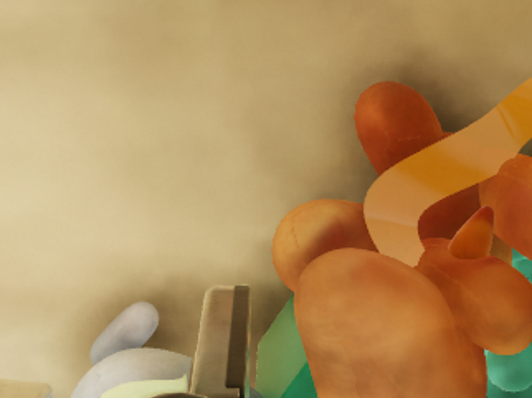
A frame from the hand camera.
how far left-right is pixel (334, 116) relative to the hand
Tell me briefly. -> Something like 10 mm to the left.
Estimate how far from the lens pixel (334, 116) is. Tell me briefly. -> Depth: 197 mm.
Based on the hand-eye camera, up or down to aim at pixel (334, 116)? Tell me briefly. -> Shift up, then it points at pixel (334, 116).
